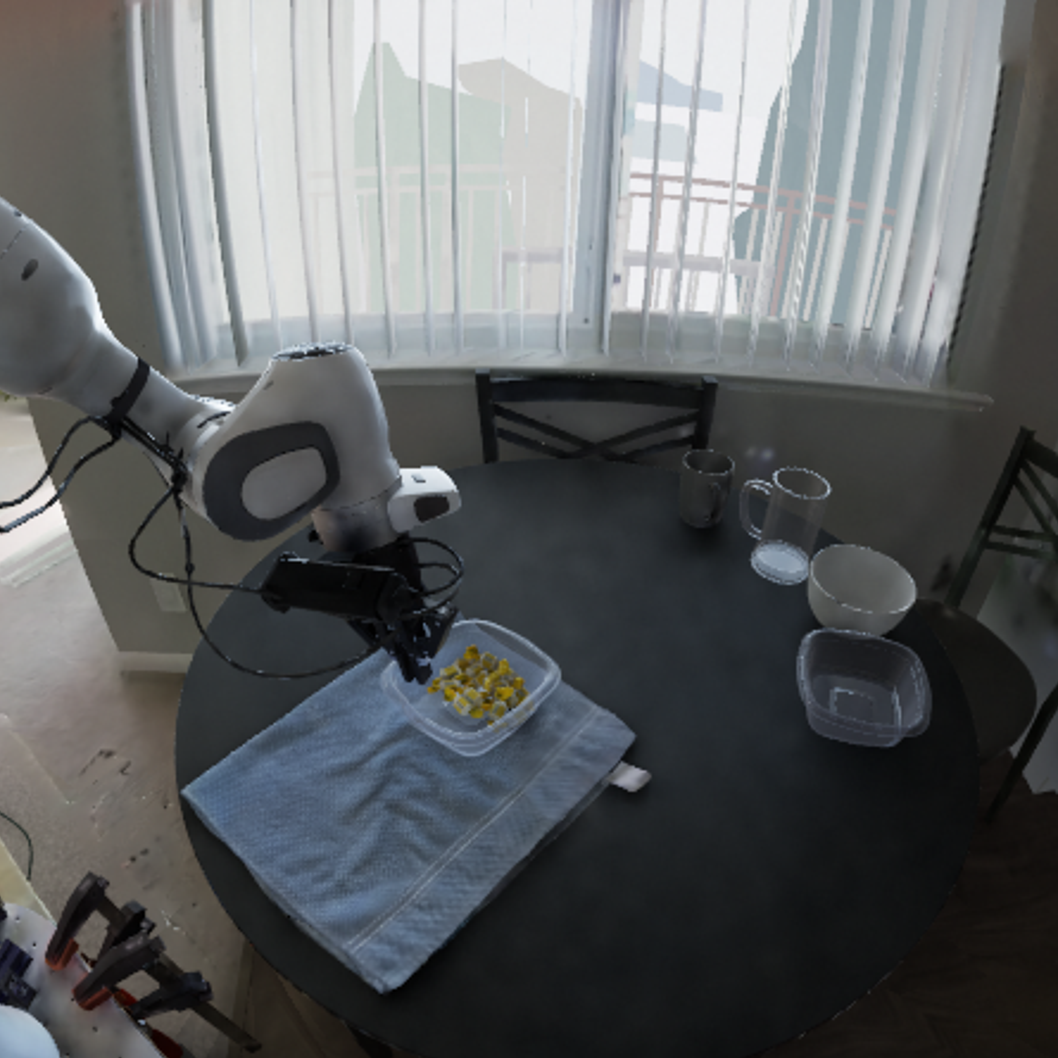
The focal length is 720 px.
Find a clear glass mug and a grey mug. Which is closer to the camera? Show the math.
Clear glass mug: at (790, 500), depth ≈ 98.9 cm
Grey mug: at (704, 490), depth ≈ 112.8 cm
Depths: 98.9 < 112.8
Closer to the camera: clear glass mug
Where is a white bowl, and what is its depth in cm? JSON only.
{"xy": [859, 588], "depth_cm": 103.1}
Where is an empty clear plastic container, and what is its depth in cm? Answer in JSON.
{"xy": [845, 707], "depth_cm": 86.3}
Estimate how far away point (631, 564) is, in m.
1.09
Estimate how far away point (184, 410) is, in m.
0.54
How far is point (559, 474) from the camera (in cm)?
129.6
